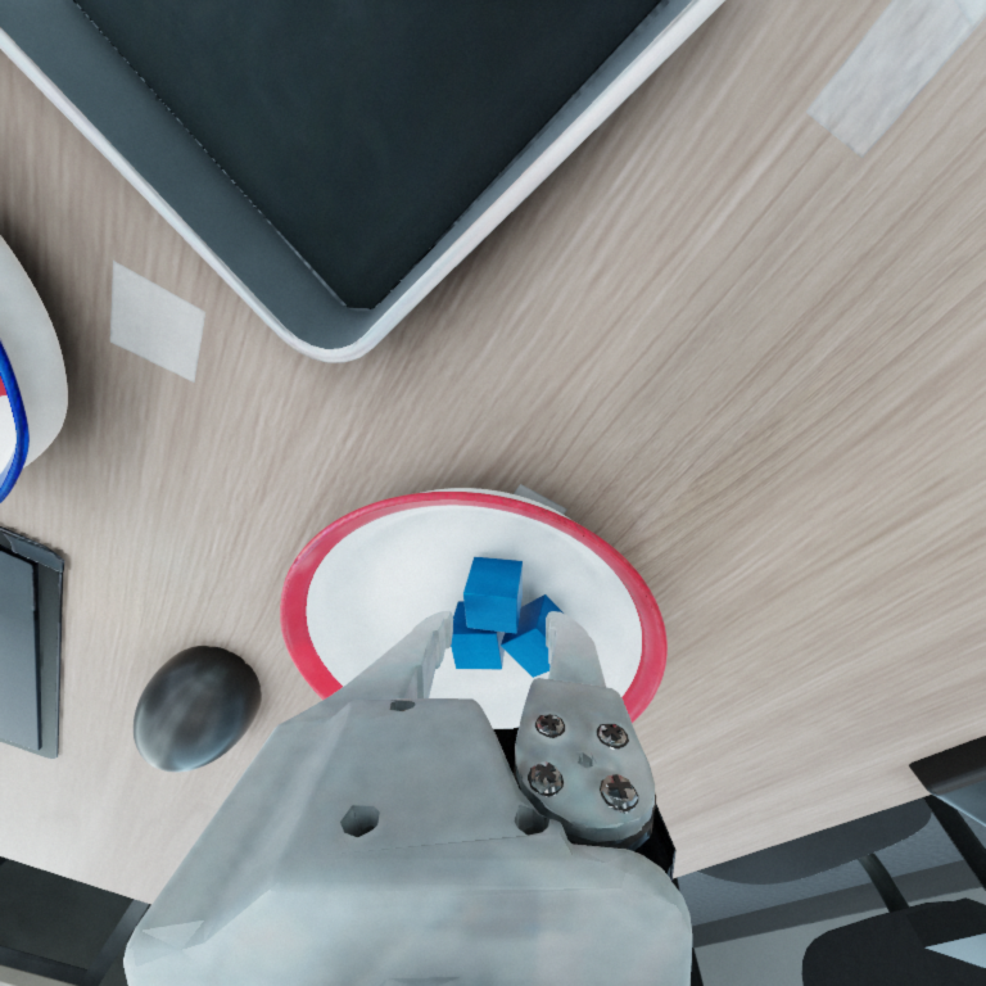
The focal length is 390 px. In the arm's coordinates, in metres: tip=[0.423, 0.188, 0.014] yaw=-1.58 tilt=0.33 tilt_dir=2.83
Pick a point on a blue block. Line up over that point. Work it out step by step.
Blue block: at (488, 579)
Where the gripper would land: (497, 610)
Gap right in the picture ≈ -0.004 m
Gap up in the picture ≈ 0.008 m
Picture right, in the arm's axes = (cos(yaw), sin(yaw)) = (cos(-1.58), sin(-1.58)) = (-0.009, -1.000)
Picture up, in the arm's axes = (-sin(yaw), cos(yaw)) = (1.000, -0.009)
Move = gap right · picture right + gap up · picture up = -0.004 · (-0.009, -1.000) + 0.008 · (1.000, -0.009) = (0.008, 0.004) m
Target = tip + move = (0.423, 0.188) + (0.008, 0.004) = (0.431, 0.192) m
Distance to move = √(0.008² + 0.004²) = 0.009 m
Lined up to begin with (within 0.02 m)? 0.009 < 0.02, so yes
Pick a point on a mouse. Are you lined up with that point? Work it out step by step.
Mouse: at (211, 715)
Where the gripper would land: (497, 610)
Gap right in the picture ≈ -0.149 m
Gap up in the picture ≈ -0.092 m
Picture right, in the arm's axes = (cos(yaw), sin(yaw)) = (cos(-1.58), sin(-1.58)) = (-0.009, -1.000)
Picture up, in the arm's axes = (-sin(yaw), cos(yaw)) = (1.000, -0.009)
Move = gap right · picture right + gap up · picture up = -0.149 · (-0.009, -1.000) + (-0.092) · (1.000, -0.009) = (-0.091, 0.150) m
Target = tip + move = (0.423, 0.188) + (-0.091, 0.150) = (0.332, 0.338) m
Distance to move = √((-0.091)² + 0.150²) = 0.175 m
Lined up (within 0.02 m)? 0.175 ≥ 0.02, so no
